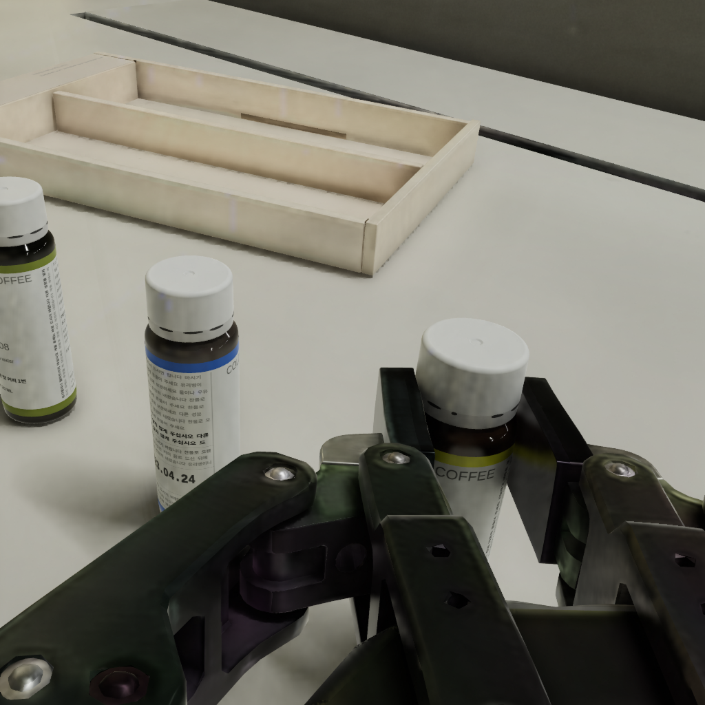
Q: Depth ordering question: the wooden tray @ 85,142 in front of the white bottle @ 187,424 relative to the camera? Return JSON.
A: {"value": false}
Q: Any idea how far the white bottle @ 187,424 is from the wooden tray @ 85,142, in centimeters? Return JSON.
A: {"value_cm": 34.7}
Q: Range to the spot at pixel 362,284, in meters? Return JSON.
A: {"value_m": 0.368}
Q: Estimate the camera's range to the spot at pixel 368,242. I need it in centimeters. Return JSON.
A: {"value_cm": 36.4}
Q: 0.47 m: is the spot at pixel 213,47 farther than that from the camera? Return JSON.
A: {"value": true}
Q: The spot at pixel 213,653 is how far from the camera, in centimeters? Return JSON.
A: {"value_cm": 10.8}
